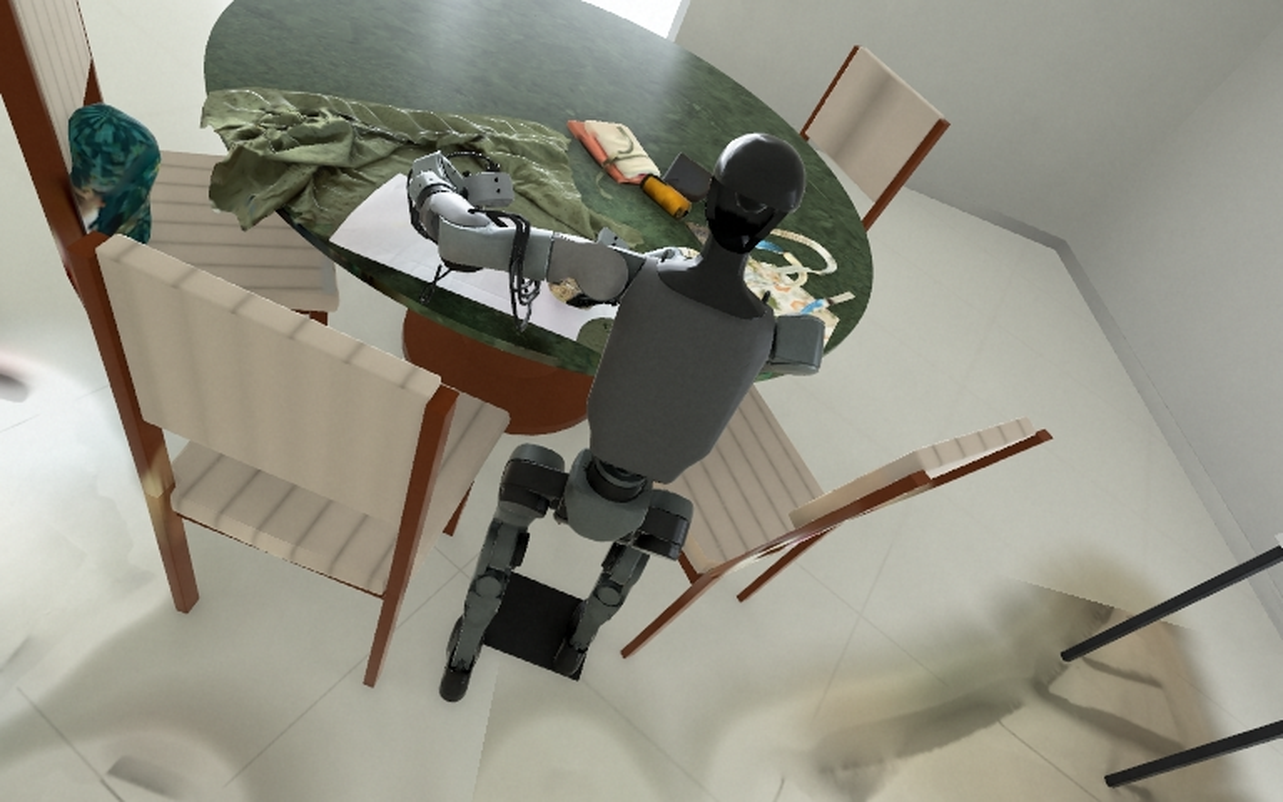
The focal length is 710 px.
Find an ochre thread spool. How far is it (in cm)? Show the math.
Position in the image: (680, 211)
Endpoints: (643, 178), (687, 215)
Apparent size = sqrt((687 - 643)^2 + (215 - 178)^2) = 57 px
Actual size: about 12.7 cm
Depth = focal length * actual size / apparent size = 710 * 12.7 / 57 = 158.2 cm
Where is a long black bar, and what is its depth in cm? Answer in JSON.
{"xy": [1238, 570], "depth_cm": 185.6}
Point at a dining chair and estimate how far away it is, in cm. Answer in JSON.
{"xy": [755, 518], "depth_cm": 155.1}
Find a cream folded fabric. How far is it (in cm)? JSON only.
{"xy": [610, 134], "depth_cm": 163.3}
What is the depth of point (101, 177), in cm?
121.9
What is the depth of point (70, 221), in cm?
123.1
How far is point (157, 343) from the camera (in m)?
0.83
